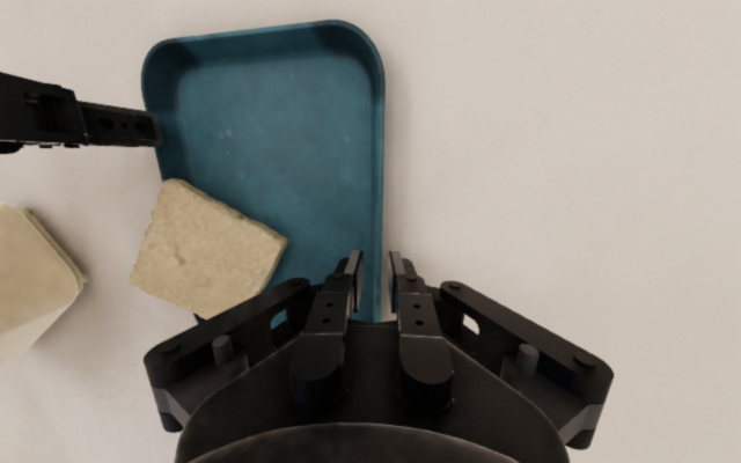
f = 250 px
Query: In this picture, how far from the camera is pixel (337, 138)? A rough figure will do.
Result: 0.17 m
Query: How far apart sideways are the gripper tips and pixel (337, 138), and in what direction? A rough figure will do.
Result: left 0.03 m
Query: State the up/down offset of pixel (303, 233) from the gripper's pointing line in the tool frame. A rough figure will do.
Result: up 0.01 m
